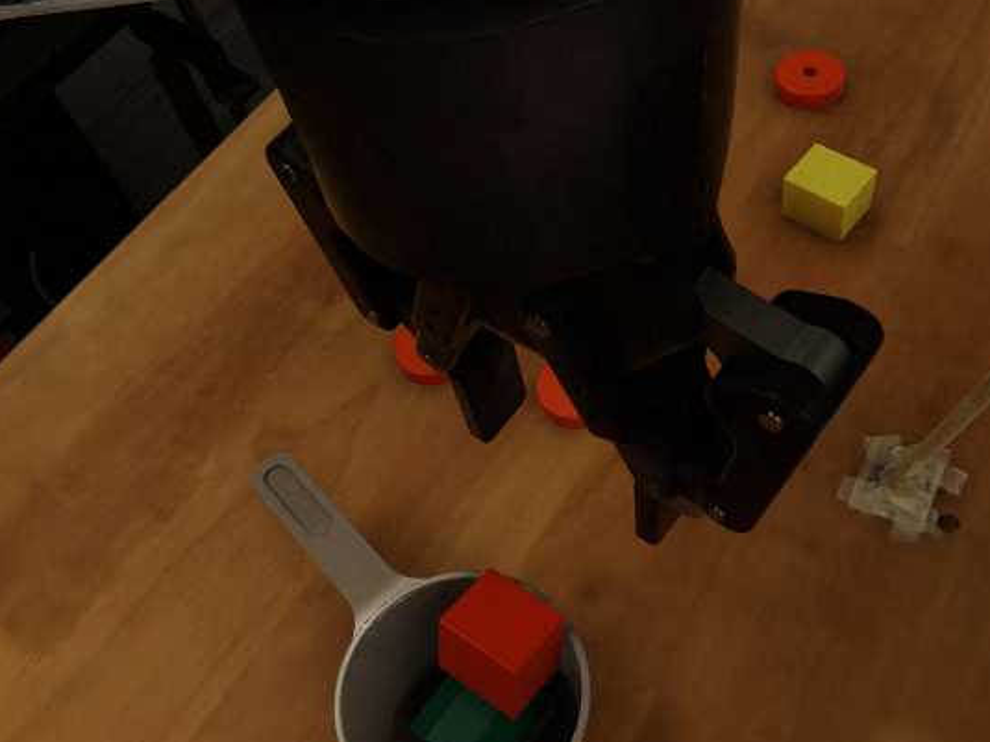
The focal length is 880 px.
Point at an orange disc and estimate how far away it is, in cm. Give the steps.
Position in the image: (800, 80)
Endpoints: (773, 80), (843, 80)
Span in pixels = 843 - 773 = 70 px
Actual span ≈ 3.7 cm
Distance from the camera = focal length * actual span / span in pixels = 880 * 3.7 / 70 = 46.5 cm
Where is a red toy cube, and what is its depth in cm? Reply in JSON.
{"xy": [500, 622], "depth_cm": 28.7}
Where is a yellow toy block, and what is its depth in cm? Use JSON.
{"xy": [816, 193], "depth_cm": 41.7}
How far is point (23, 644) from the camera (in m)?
0.383
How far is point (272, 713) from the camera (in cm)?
35.7
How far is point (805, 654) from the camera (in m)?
0.346
